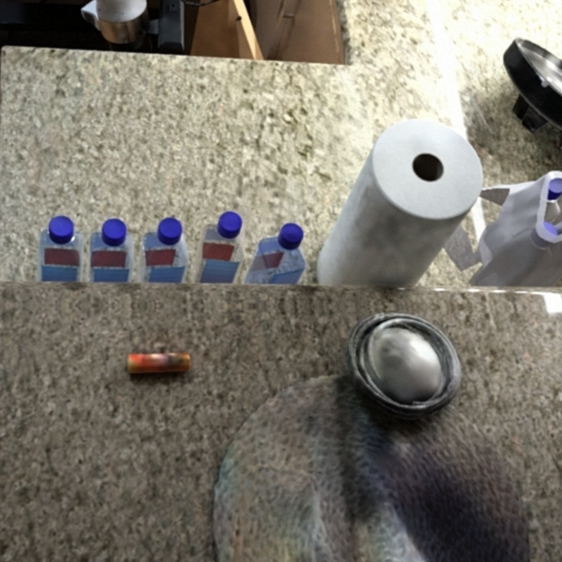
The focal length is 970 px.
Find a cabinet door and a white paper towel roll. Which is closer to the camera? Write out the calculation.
Cabinet door: at (308, 14), depth ≈ 199.1 cm
White paper towel roll: at (366, 235), depth ≈ 124.5 cm
Comparison: 124.5 < 199.1
Closer: white paper towel roll
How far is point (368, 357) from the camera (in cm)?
120.3
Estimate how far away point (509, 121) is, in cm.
162.6
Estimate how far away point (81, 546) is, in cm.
107.8
